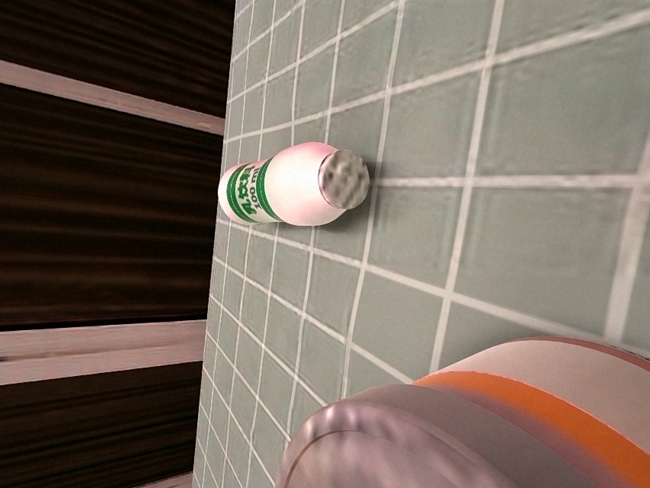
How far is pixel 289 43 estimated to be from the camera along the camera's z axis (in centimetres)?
23.2

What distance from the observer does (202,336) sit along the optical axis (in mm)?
484

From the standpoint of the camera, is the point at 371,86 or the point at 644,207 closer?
the point at 644,207

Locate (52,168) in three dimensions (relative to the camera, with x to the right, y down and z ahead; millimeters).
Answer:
(-439, -123, 570)

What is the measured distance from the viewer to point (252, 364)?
0.258 m

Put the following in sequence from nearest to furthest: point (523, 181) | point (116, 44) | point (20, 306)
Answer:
point (523, 181)
point (20, 306)
point (116, 44)

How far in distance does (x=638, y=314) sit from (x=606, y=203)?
2.7 cm

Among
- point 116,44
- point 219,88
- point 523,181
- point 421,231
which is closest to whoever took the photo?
point 523,181

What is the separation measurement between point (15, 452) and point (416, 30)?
27.60 inches

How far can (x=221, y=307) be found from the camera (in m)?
0.324

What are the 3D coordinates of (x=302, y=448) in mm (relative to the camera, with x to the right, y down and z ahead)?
(-4, 39, 67)

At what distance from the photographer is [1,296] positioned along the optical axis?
40.1 centimetres

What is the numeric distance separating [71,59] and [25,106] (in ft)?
0.402

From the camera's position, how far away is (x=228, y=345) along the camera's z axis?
0.998 feet

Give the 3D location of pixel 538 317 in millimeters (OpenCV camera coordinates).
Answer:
(59, 20, 96)

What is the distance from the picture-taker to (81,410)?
47.9 cm

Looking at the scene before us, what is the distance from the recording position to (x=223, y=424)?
30.5 cm

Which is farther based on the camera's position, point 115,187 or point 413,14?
point 115,187

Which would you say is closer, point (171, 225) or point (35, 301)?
point (35, 301)

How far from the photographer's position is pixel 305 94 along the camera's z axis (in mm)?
211

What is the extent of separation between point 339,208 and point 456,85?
61 mm

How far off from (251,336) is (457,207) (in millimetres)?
193

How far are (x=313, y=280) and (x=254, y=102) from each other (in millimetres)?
166
